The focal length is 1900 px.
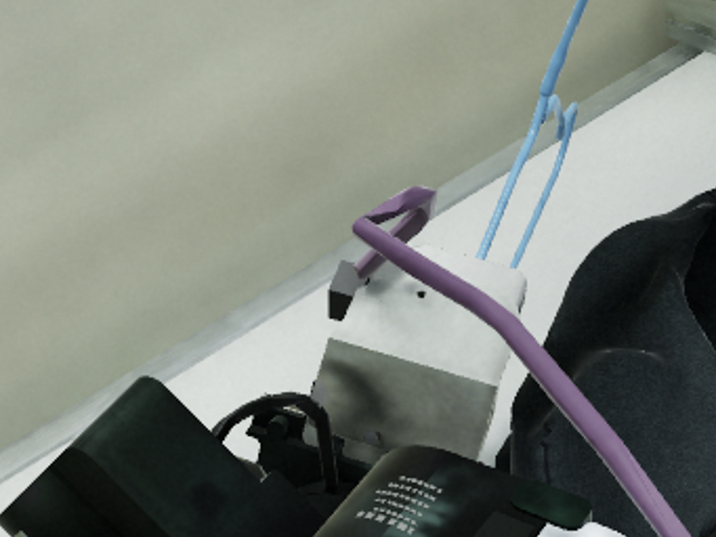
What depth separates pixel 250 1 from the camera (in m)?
1.298

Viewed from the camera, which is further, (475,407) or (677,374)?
(677,374)

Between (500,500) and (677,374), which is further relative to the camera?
(677,374)

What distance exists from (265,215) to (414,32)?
176mm

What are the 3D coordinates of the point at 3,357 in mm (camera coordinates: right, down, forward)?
(-240, 60, 1268)

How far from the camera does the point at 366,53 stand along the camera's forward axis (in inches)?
54.88

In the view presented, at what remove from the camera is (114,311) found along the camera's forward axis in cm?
132.1

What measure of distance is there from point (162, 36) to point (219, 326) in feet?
0.735

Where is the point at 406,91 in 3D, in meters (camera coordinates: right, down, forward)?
(0.035, -0.132, 1.439)

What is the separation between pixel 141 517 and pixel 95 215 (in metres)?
0.756

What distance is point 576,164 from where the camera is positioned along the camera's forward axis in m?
1.472

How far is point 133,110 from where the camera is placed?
1.263 meters

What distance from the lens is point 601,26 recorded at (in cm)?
156.7

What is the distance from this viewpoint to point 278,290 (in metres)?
1.392

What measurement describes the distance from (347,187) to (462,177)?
10.2 cm

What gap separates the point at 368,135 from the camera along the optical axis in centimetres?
142.9
